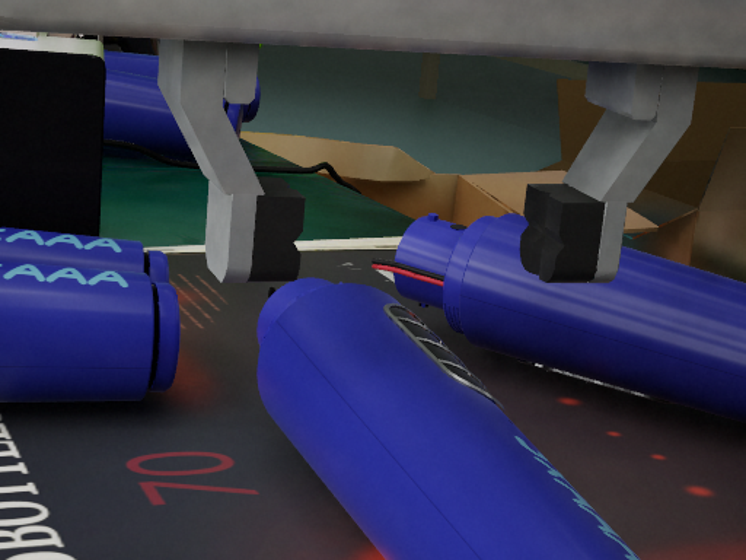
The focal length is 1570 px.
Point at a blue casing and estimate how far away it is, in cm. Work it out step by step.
Location: (410, 428)
Edge pixels: (352, 519), (490, 395)
Size in the image = √((490 - 352)² + (519 - 395)²) = 186 px
Actual size ≈ 3.7 cm
Depth = focal length · actual size / size in the image = 1570 · 3.7 / 186 = 31.2 cm
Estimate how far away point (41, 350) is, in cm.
37.1
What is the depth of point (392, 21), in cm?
28.0
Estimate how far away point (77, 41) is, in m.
0.46
